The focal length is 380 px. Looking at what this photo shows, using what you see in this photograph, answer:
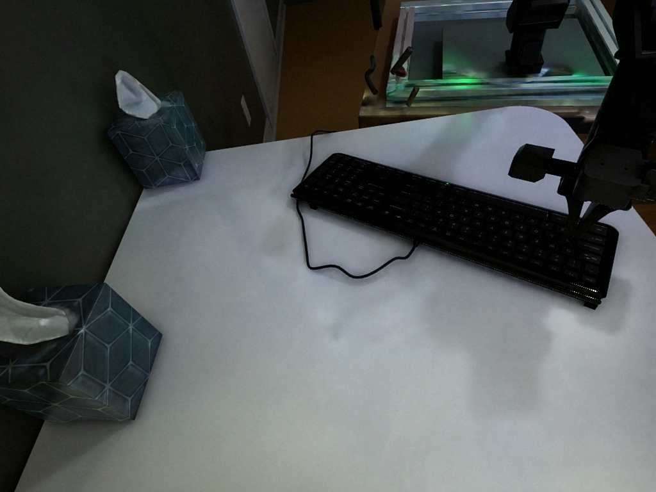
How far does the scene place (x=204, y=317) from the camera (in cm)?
52.7

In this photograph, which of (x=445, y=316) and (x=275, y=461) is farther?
(x=445, y=316)

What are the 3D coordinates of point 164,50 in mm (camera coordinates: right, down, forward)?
(-407, -486, 952)

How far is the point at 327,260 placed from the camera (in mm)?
559

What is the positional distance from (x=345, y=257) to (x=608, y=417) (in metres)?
0.345

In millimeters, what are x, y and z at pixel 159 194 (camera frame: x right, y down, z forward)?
(-317, -97, 720)

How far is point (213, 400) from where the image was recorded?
0.450 m

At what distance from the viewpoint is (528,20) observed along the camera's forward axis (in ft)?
2.192

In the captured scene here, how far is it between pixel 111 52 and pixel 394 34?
0.698 metres

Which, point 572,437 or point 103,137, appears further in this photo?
point 103,137

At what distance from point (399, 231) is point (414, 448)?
0.279 m

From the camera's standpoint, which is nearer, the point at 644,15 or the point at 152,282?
the point at 644,15

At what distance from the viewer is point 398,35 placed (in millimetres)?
936

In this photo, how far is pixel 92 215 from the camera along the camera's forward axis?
2.015 feet

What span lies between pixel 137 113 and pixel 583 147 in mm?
656

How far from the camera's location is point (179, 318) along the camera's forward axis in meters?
0.531

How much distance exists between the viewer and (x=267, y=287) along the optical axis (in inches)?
21.37
